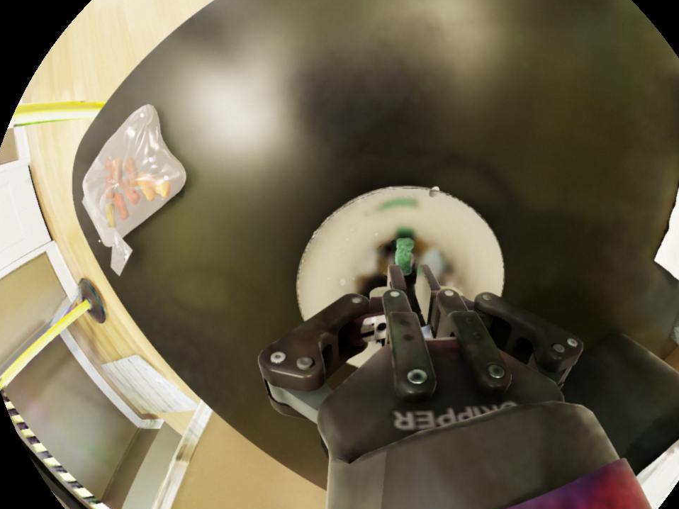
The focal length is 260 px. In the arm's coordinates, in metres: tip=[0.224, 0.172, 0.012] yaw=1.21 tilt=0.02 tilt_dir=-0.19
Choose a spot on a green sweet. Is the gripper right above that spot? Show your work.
Green sweet: pixel (404, 246)
Where the gripper would land: (402, 264)
Offset right in the picture ≈ 0.000 m
Offset up in the picture ≈ 0.014 m
Picture right, in the arm's axes = (cos(yaw), sin(yaw)) = (cos(1.21), sin(1.21)) = (0.353, 0.936)
Picture up, in the arm's axes = (-sin(yaw), cos(yaw)) = (-0.936, 0.353)
Move = offset right · picture right + offset up · picture up = 0.000 · (0.353, 0.936) + 0.014 · (-0.936, 0.353) = (-0.013, 0.005) m
Goal = tip + move = (0.224, 0.172) + (-0.013, 0.005) = (0.211, 0.177) m
Length of the move = √((-0.013)² + 0.005²) = 0.014 m
Lined up (within 0.02 m)? 0.014 < 0.02, so yes
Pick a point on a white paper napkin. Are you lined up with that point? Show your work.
White paper napkin: pixel (659, 261)
Where the gripper would land: (402, 264)
Offset right in the picture ≈ 0.377 m
Offset up in the picture ≈ 0.011 m
Picture right, in the arm's axes = (cos(yaw), sin(yaw)) = (cos(1.21), sin(1.21)) = (0.353, 0.936)
Picture up, in the arm's axes = (-sin(yaw), cos(yaw)) = (-0.936, 0.353)
Move = offset right · picture right + offset up · picture up = 0.377 · (0.353, 0.936) + 0.011 · (-0.936, 0.353) = (0.123, 0.357) m
Goal = tip + move = (0.224, 0.172) + (0.123, 0.357) = (0.347, 0.529) m
Length of the move = √(0.123² + 0.357²) = 0.378 m
Lined up (within 0.02 m)? 0.378 ≥ 0.02, so no
